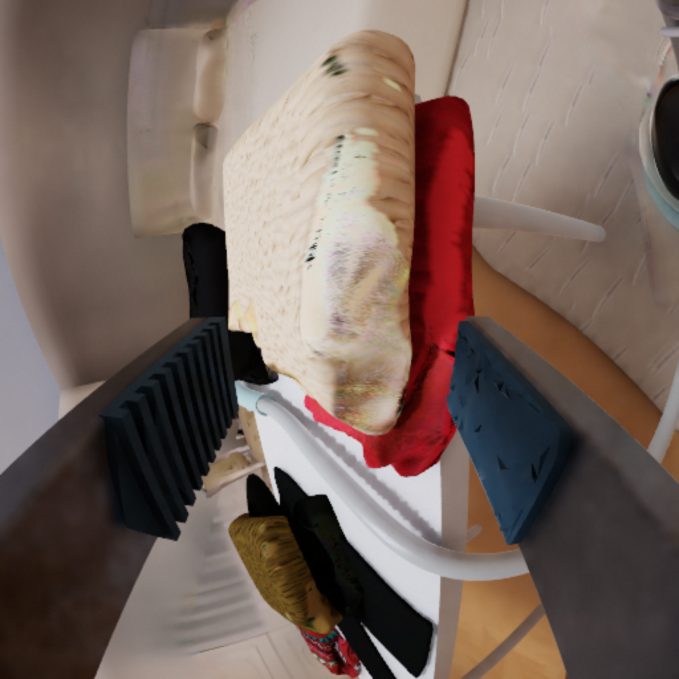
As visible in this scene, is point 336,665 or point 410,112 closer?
point 410,112

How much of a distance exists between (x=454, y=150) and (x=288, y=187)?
8.2 centimetres

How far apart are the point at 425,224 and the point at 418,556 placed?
242mm

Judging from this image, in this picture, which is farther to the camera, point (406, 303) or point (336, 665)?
point (336, 665)

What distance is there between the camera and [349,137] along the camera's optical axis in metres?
0.116

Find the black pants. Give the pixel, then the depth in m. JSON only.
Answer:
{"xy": [403, 621], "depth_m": 0.300}

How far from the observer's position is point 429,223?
0.154m

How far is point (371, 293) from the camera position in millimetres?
144

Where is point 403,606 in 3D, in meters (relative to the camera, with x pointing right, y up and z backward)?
(0.074, -0.309, -0.296)

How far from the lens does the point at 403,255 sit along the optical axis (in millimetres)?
139

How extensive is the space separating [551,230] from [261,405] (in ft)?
1.768

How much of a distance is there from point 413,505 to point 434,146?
0.896ft

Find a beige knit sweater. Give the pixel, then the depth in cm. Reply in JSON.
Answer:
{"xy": [354, 108], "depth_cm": 11.2}

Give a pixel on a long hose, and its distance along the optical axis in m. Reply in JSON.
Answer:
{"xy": [382, 524], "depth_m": 0.255}

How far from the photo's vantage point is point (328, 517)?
43.2 cm

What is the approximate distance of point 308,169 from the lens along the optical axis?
0.128 meters

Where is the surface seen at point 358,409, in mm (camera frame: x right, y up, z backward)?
(11, -40, -189)

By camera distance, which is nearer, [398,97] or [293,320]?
[398,97]

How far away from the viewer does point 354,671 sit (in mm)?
555

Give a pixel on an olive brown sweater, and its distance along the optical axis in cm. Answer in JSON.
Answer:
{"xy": [276, 544], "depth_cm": 41.5}

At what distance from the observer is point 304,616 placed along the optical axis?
378 millimetres
